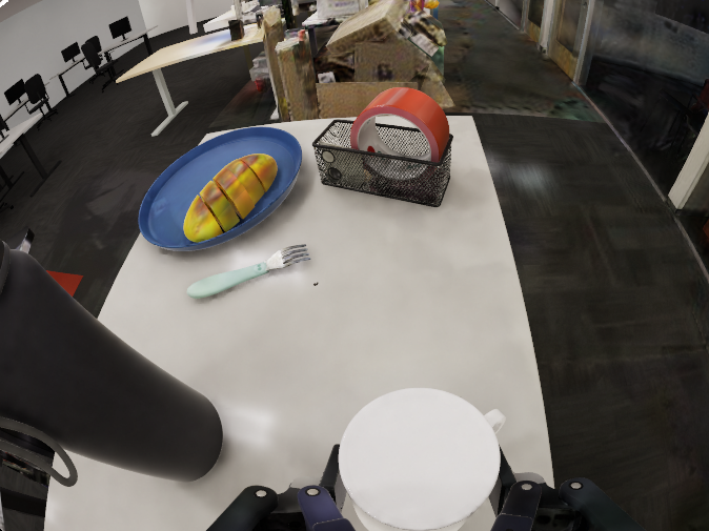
Q: You're trying to reach the red tape roll at (436, 124). Move left or right? Return JSON.
A: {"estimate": "right"}
Q: How deep is the fork at (237, 276) relative to the fingertips, in the gripper's pointing direction (centimeters)? Return JSON.
A: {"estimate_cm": 15.6}
Q: Report fingertip-to-yellow toy bread at (235, 184) range. Use centimeters. Return JSON.
A: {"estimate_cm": 33.4}
Q: Give me the side offset to the fork at (237, 276), measured from the fingertips. Use centimeters. Return JSON. Positive means left.
A: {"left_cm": 16.9}
